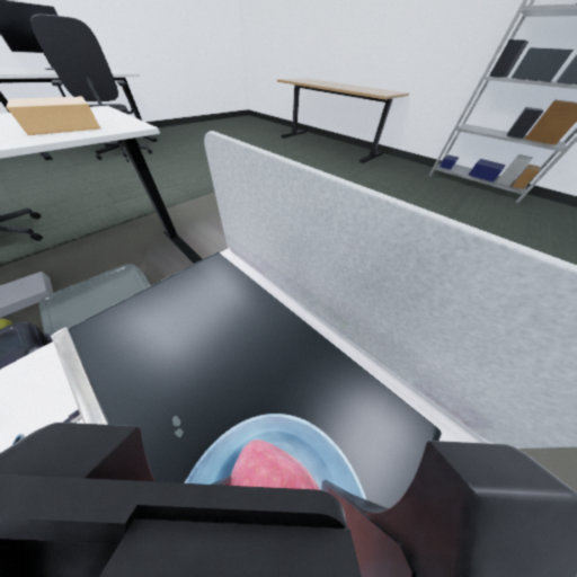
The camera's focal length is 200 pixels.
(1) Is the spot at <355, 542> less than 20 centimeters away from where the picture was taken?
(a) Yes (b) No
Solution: a
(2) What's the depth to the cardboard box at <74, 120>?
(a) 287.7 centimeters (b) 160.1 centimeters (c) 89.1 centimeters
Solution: c
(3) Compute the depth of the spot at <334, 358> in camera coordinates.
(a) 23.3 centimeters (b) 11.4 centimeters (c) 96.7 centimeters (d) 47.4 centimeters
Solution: a
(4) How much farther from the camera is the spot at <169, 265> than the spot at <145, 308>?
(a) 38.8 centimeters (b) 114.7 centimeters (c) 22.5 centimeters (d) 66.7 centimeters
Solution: b
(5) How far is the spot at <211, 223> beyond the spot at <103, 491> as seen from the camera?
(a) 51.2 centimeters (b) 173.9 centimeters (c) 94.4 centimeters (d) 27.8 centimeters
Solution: b
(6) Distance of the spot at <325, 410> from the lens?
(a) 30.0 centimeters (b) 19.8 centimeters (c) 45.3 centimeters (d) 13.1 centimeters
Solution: b
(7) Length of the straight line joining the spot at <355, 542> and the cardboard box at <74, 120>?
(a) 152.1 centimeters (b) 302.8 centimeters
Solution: a
